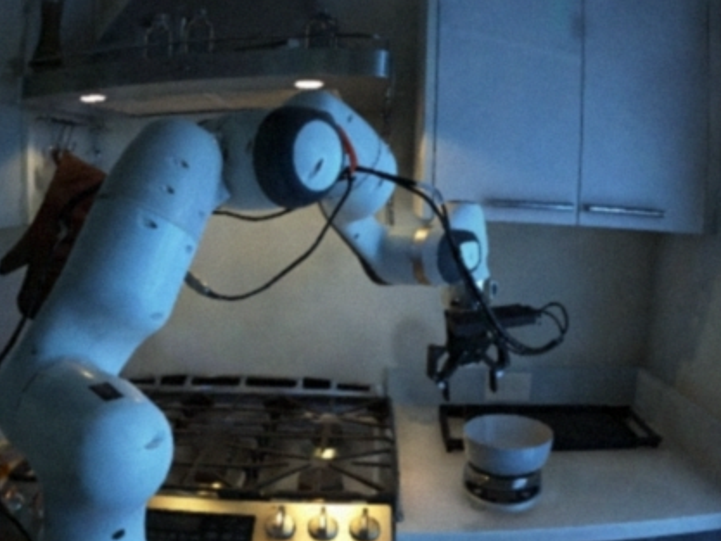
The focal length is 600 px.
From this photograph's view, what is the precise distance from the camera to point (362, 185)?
722 mm

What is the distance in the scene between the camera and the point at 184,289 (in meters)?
1.563

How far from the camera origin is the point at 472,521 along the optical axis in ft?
3.182

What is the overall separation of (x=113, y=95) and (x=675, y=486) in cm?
138.5

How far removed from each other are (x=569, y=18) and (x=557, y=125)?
0.236m

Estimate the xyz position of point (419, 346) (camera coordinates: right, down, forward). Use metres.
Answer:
(0.154, 0.200, 1.564)

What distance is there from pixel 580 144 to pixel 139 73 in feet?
2.848

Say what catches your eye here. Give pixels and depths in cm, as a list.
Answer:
- bowl (505,432): 118.8 cm
- black tray (588,434): 129.4 cm

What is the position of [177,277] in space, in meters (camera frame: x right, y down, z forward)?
(-0.165, 0.004, 0.524)

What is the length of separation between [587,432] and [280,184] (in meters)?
1.065

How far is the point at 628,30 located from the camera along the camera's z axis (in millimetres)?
1122

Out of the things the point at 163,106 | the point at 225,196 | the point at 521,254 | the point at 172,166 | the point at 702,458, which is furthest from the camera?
the point at 521,254

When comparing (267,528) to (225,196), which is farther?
(267,528)

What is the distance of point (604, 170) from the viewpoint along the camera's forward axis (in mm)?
1165

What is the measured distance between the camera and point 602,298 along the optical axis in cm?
153.0

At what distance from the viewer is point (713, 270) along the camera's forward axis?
1.186 m

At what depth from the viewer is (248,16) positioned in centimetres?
112.4

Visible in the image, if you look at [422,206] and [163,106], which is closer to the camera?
[422,206]
